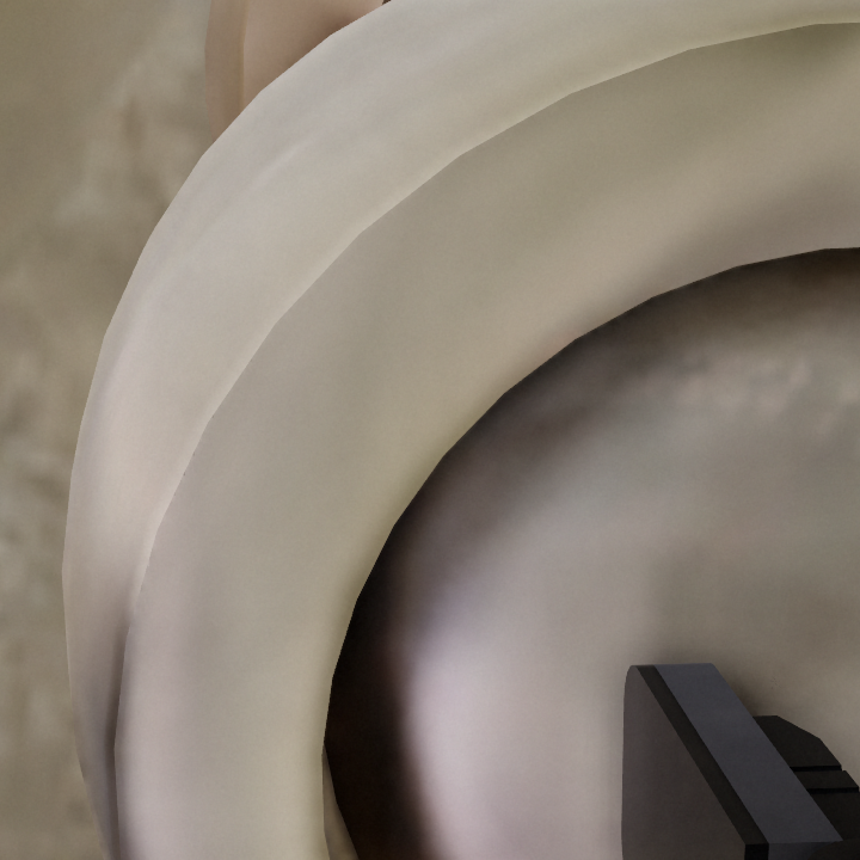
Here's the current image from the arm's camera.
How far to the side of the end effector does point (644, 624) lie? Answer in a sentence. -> It comes to 33mm right.
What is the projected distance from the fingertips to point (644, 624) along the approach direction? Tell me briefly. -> About 12mm, forward only.
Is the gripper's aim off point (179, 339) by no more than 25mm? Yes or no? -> no
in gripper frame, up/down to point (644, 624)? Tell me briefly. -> 11mm up relative to the gripper axis.
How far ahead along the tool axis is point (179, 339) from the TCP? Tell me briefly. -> 8mm in the pointing direction.
